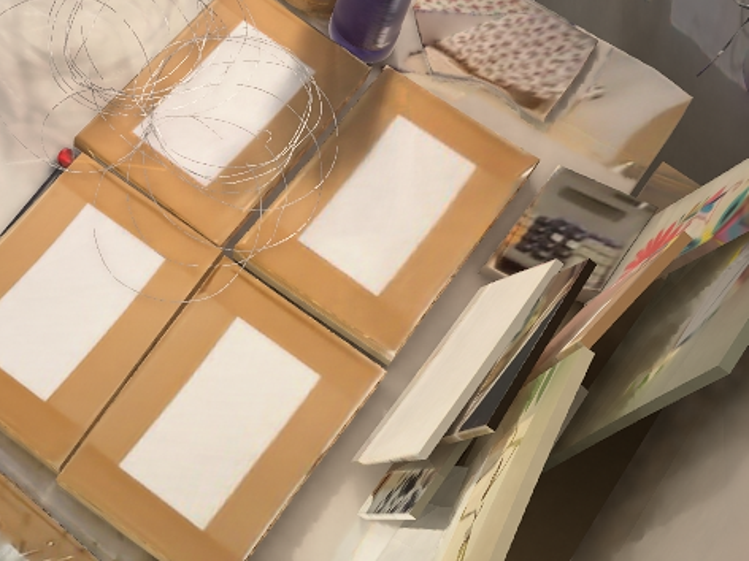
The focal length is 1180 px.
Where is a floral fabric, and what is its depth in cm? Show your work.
Location: (456, 35)
Endpoints: (412, 7), (575, 78)
Span in the image = sqrt((575 - 412)^2 + (78 - 7)^2) = 178 px
Actual span: about 24.9 cm
Depth = focal length * actual span / span in the image = 1180 * 24.9 / 178 = 165.1 cm
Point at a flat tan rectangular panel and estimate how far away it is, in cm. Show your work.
Location: (210, 450)
Endpoints: (134, 541), (304, 314)
Span in the image = sqrt((304 - 134)^2 + (541 - 314)^2) = 284 px
Actual span: about 34.1 cm
Depth = focal length * actual span / span in the image = 1180 * 34.1 / 284 = 141.7 cm
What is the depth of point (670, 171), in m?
1.61
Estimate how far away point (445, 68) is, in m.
1.64
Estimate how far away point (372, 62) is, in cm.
163.4
